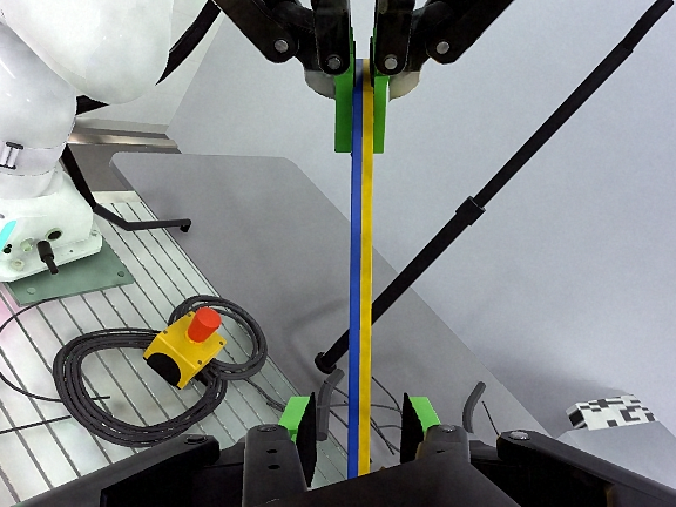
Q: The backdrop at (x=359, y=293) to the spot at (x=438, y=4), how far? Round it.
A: 11 centimetres.
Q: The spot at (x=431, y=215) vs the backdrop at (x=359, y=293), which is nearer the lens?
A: The backdrop at (x=359, y=293).
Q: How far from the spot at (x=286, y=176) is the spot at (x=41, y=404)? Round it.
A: 91 centimetres.
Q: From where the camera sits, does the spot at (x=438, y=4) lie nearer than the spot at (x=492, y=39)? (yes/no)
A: Yes.
